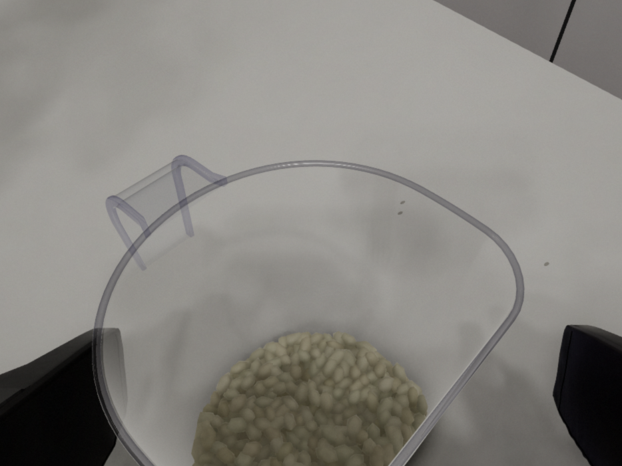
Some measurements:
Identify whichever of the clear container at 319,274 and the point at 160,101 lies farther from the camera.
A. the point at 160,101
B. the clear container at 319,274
A
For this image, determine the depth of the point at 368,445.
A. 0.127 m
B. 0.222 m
A
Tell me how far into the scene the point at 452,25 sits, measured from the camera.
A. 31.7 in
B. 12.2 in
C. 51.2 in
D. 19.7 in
B
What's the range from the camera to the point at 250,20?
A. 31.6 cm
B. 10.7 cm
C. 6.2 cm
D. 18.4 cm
A
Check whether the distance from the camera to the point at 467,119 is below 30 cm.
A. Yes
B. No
A
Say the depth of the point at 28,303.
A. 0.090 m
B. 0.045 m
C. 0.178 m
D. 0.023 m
C
